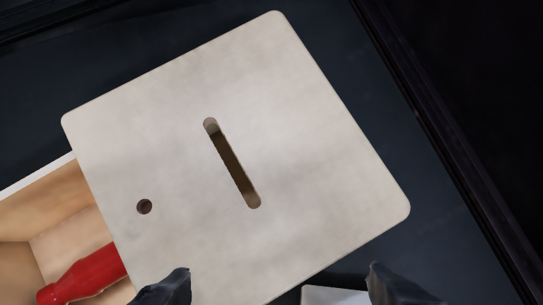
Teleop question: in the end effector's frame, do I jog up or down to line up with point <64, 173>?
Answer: The gripper should go down.
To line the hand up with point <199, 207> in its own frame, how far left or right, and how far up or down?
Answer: Move 0.041 m left and 0.022 m down.
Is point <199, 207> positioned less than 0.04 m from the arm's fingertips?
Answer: no
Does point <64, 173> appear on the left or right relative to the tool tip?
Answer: Left, I think.
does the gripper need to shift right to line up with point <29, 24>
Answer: no
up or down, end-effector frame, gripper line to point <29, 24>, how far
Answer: Shift 0.039 m up to line up.
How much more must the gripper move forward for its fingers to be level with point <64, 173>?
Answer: Looks like 0.101 m.
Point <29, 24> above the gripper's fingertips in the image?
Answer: Yes.
